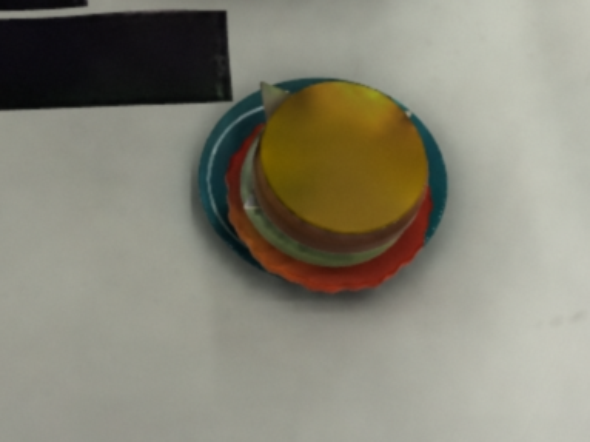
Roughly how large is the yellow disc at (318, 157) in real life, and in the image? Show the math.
True span ≈ 6.4 cm
Edges: (260, 157), (426, 157)
Span in the image = 426 − 260 = 166 px
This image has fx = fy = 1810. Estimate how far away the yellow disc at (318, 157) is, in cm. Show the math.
Depth = focal length × true span ÷ span in the image = 1810 × 6.4 ÷ 166 = 69.8 cm
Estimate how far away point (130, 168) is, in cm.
72.7
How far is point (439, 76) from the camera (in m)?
0.771
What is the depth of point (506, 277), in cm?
71.5
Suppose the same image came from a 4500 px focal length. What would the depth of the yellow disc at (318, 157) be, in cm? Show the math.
Depth = focal length × true span ÷ span in the image = 4500 × 6.4 ÷ 166 = 173.5 cm
